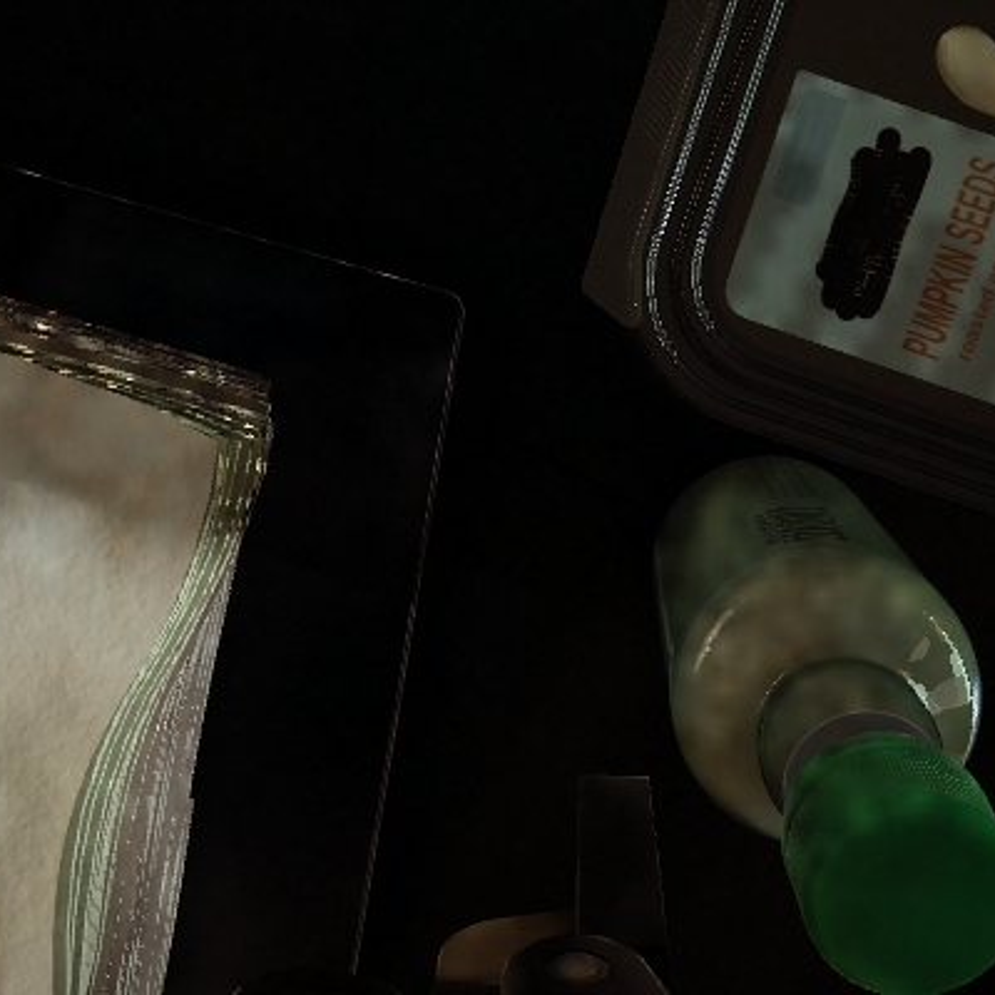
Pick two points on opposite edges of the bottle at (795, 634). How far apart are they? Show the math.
Physical size ≈ 4.3 cm
Endpoints: (666, 687), (930, 580)
Apparent size = √((930 − 666)² + (687 − 580)²) = 285 px
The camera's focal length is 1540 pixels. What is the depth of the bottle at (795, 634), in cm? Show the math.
Depth = focal length × physical size / apparent size = 1540 × 4.3 / 285 = 23.2 cm
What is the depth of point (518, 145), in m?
0.320
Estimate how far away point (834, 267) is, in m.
0.317
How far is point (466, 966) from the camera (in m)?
0.128
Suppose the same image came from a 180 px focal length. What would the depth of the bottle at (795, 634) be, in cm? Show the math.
Depth = focal length × physical size / apparent size = 180 × 4.3 / 285 = 2.7 cm
